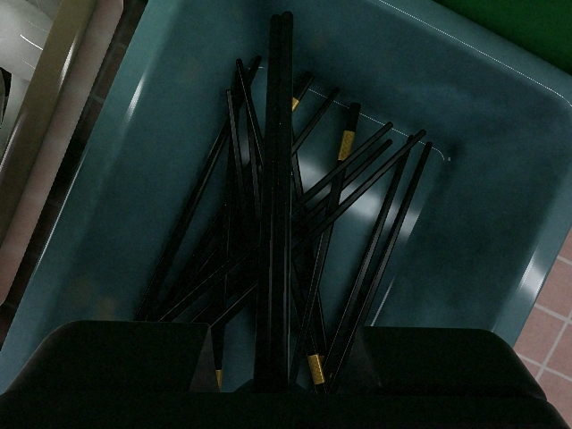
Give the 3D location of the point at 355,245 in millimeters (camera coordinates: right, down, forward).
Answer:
(50, 22, 277)

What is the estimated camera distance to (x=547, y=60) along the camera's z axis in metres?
0.19

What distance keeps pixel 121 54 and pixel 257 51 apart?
9.5 centimetres

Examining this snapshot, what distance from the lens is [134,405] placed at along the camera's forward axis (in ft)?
0.12

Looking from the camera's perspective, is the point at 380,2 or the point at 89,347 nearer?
the point at 89,347

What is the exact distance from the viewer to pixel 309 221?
26.3cm

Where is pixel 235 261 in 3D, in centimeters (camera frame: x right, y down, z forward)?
(-3.3, 3.0, 25.1)

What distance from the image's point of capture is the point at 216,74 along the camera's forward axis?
0.23 m

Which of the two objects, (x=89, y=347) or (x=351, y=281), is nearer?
(x=89, y=347)

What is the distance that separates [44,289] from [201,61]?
0.14 meters

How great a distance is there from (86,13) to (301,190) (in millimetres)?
155

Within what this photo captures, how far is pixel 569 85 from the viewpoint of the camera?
18.8 centimetres

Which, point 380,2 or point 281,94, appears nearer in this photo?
point 281,94

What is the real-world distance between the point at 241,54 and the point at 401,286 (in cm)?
19.0

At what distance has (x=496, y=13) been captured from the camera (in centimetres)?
17.6

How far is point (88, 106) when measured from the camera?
10.53 inches

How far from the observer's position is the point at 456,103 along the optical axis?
225 millimetres
